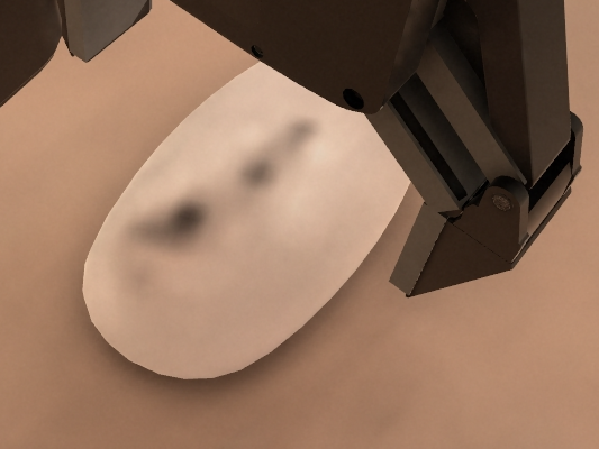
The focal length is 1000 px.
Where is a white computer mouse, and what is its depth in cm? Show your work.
Position in the image: (175, 291)
Opposite edges: (151, 154), (323, 305)
Apparent size = √((323 − 151)² + (305 − 154)²) = 229 px
Actual size ≈ 6.0 cm
Depth = focal length × actual size / apparent size = 1000 × 6.0 / 229 = 26.2 cm
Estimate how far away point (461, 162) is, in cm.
20.6
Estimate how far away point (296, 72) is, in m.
0.188
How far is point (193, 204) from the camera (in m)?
0.251
